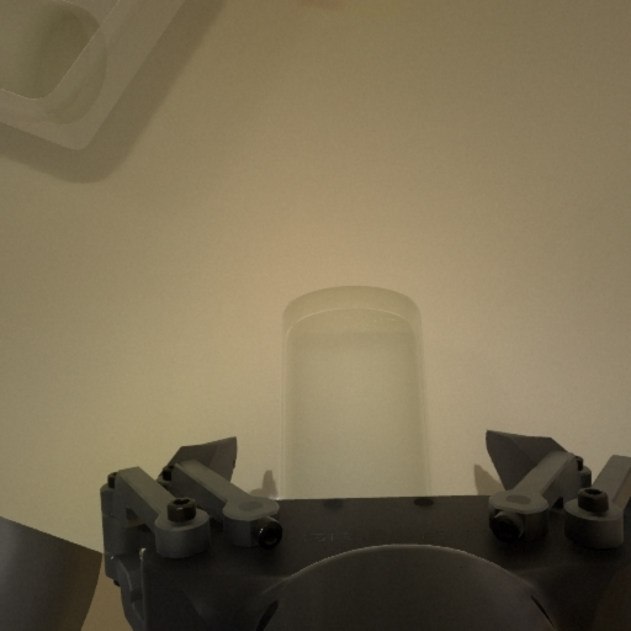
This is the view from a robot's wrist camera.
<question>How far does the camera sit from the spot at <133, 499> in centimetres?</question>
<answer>13.4cm.</answer>
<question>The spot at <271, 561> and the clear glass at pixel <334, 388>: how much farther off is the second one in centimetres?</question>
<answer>12.4cm.</answer>
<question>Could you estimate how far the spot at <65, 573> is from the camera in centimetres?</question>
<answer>74.5cm.</answer>
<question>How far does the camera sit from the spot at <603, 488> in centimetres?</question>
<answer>12.5cm.</answer>
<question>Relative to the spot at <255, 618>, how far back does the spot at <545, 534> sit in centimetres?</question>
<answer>2.2cm.</answer>
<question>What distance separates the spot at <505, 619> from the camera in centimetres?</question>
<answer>7.4cm.</answer>
